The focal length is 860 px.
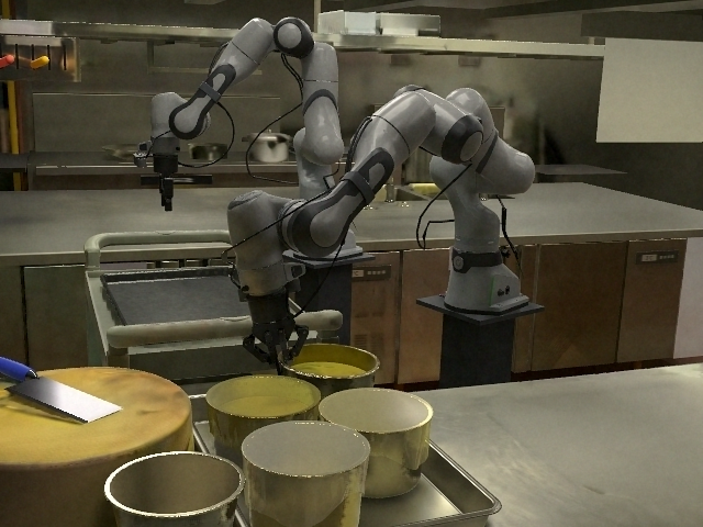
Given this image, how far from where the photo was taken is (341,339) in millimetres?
2746

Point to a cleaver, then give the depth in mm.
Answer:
(60, 395), 1438 mm

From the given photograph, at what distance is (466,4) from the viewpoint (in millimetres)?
1287

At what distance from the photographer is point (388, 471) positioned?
1386mm

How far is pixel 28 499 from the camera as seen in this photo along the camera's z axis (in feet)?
3.95

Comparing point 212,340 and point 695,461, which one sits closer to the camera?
point 695,461

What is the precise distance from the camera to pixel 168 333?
1.69 metres

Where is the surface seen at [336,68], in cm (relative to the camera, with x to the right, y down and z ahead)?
(-4.4, -57.8, 253.6)

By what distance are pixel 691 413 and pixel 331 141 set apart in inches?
48.40

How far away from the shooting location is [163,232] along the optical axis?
8.720 ft

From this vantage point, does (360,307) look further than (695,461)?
Yes

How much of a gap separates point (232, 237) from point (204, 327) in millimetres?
241

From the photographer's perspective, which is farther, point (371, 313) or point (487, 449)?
point (371, 313)

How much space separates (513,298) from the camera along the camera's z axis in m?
2.17

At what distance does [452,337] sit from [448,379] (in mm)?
115

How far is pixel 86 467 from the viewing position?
1.22m

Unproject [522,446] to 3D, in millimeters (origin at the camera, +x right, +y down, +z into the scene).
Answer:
(326, 349, 1633)

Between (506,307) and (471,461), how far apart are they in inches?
24.59
